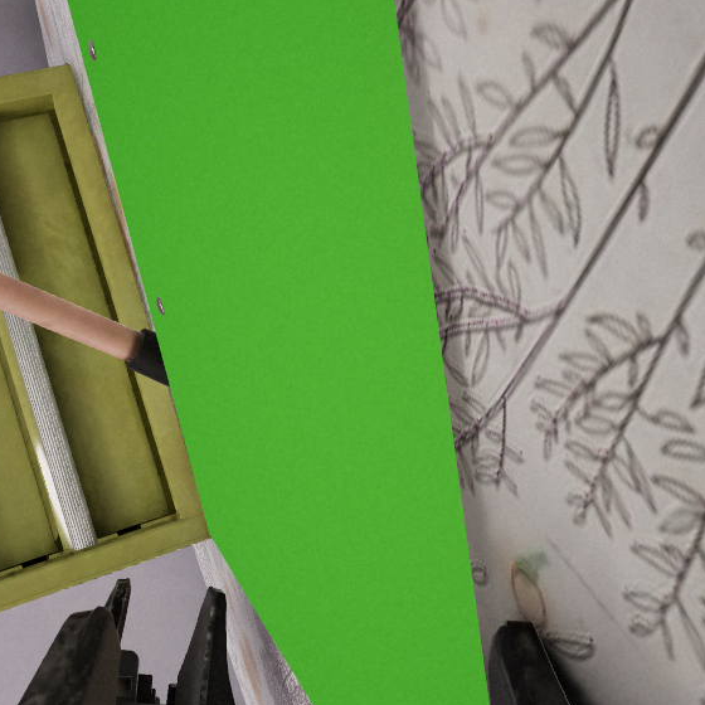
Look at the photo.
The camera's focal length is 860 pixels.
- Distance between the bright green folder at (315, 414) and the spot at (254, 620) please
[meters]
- About 0.27 meters.
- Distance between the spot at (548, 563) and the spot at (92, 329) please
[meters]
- About 0.27 meters.
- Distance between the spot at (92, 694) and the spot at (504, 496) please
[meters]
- About 0.06 meters.
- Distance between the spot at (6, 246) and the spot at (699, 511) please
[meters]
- About 0.45 meters.
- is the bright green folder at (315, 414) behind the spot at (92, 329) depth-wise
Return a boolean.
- false
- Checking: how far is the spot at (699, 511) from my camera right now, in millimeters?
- I'd estimate 77 millimeters.
